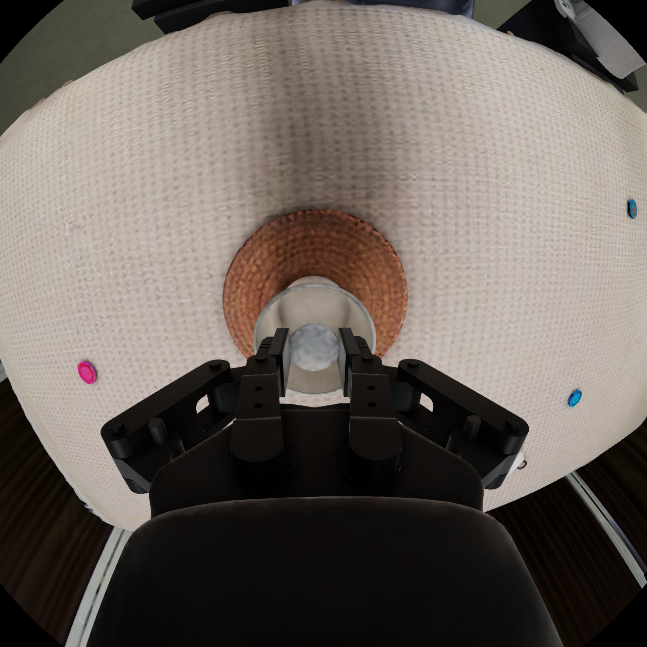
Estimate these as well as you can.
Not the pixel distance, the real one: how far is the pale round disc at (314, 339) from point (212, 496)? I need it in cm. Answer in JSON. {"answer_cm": 10.7}
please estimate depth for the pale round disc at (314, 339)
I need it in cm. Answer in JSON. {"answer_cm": 15.2}
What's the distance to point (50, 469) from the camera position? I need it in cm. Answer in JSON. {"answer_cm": 41.5}
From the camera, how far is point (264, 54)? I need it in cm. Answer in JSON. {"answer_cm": 16.4}
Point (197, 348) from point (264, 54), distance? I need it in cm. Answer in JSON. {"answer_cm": 27.7}
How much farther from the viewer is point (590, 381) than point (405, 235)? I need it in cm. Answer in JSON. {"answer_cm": 7.4}
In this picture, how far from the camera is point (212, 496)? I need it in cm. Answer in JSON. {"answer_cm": 5.1}
